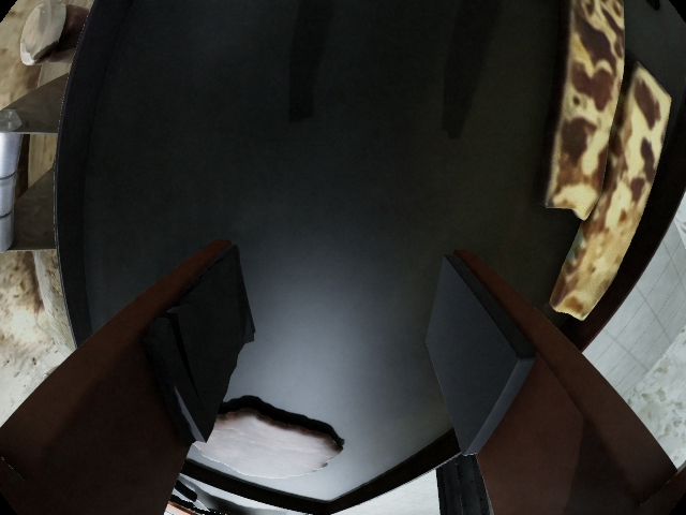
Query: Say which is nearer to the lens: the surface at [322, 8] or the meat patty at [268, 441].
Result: The surface at [322, 8]
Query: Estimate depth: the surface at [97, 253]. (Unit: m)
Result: 0.12 m
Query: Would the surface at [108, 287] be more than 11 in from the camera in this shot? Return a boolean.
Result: False
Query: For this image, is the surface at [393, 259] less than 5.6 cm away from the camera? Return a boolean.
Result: False
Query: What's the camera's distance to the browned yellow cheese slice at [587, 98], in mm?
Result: 71 mm
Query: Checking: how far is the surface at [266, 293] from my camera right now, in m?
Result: 0.12 m
